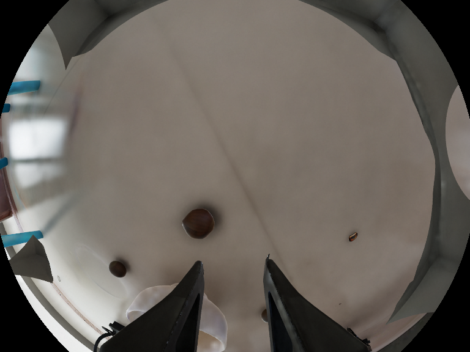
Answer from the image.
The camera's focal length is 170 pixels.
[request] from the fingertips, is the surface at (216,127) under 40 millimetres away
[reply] no
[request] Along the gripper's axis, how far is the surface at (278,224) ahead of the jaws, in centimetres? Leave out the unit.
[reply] 5.2
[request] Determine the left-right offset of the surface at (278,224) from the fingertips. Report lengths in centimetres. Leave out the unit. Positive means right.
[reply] 3.9
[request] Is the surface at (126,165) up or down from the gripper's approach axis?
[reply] up
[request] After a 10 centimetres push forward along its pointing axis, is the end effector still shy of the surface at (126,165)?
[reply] no
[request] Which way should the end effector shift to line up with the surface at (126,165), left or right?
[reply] left
